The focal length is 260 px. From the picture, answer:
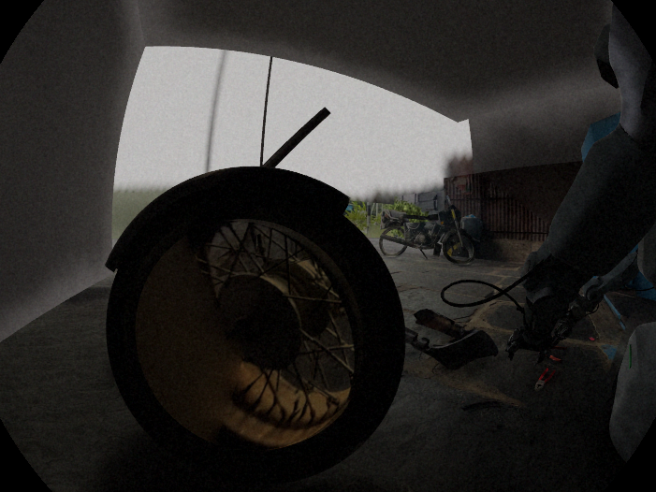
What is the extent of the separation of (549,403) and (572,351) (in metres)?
0.478

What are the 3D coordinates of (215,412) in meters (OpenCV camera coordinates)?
(-0.202, 0.301, 0.365)

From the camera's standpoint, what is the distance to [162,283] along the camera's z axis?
430mm

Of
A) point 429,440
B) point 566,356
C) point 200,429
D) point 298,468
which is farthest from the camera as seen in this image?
point 566,356

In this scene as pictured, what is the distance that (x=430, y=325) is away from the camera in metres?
1.161

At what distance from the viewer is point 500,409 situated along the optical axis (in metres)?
0.524

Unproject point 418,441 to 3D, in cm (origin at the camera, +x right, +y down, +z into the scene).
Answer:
(22.2, 47.9, 47.5)

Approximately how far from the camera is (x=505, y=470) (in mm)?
305

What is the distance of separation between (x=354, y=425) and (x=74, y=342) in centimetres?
123.3

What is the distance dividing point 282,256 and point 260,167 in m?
0.186

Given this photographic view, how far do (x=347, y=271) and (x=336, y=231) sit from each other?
2.99 inches

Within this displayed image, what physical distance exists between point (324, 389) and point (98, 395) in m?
0.732

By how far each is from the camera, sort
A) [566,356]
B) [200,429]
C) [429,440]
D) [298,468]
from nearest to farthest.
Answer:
[298,468] < [200,429] < [429,440] < [566,356]

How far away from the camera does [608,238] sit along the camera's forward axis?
5.95 inches

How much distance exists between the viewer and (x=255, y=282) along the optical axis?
1.442ft

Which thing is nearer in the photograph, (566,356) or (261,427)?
(261,427)

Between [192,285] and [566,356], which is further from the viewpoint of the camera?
[566,356]

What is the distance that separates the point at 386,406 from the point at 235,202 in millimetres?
469

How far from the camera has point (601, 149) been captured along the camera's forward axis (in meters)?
0.130

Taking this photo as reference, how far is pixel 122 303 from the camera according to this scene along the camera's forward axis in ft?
1.268

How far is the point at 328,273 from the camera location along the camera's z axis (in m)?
0.470

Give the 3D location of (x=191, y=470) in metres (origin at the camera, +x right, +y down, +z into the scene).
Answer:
(-0.288, 0.480, 0.339)

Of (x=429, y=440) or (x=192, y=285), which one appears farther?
(x=429, y=440)
